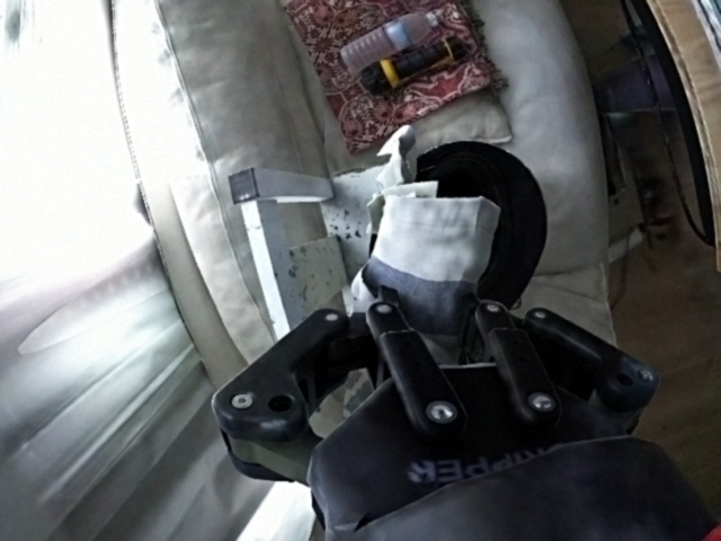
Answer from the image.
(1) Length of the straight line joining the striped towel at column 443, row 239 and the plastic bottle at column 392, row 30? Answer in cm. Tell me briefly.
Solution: Straight line: 59.4 cm.
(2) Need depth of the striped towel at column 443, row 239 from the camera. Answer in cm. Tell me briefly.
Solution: Estimated at 12.9 cm.
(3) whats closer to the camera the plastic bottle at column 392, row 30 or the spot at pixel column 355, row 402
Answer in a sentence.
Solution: The plastic bottle at column 392, row 30 is nearer the lens.
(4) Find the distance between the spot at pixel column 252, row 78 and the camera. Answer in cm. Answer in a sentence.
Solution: I'd estimate 52.7 cm.
